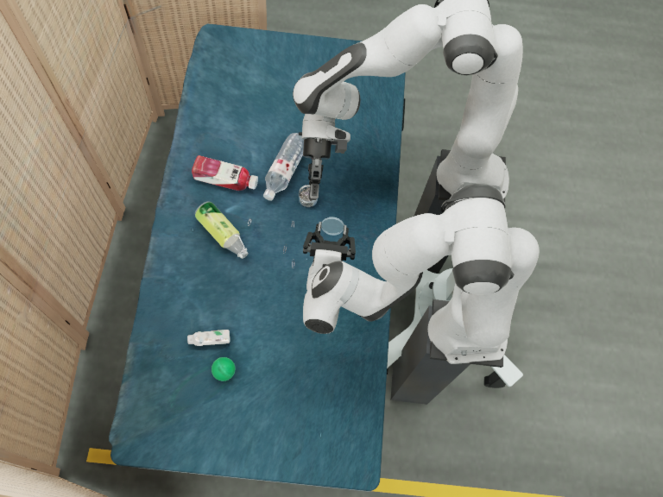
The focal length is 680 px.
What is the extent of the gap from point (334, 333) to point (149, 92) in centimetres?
149.2

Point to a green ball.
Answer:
(226, 367)

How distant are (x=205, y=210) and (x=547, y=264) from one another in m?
1.550

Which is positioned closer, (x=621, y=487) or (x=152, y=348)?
(x=152, y=348)

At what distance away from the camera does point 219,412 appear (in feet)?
5.889

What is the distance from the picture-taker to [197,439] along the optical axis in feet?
5.790

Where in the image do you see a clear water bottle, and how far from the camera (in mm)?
(293, 156), 2034 mm

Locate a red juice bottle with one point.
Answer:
(214, 174)

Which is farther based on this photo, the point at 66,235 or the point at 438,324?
the point at 66,235

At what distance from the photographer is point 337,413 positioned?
1.811m

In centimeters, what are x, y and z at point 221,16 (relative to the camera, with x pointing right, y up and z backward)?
(-40.3, 84.8, -247.8)

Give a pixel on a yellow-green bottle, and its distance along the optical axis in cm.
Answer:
(212, 217), 193.9 cm

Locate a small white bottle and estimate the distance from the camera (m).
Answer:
(220, 336), 1.835 m

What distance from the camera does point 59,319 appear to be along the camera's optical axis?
2291 mm

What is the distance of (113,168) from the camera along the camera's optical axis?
259.9 cm

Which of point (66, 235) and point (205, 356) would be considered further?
point (66, 235)

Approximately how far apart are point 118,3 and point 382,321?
4.656ft

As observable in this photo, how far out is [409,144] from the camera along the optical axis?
3.011 metres

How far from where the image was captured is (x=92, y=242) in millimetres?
2506

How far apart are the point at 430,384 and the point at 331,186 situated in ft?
2.425

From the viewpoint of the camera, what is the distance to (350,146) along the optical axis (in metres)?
2.132

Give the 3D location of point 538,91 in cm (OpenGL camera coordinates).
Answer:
(96.5, 73.6, -316.2)
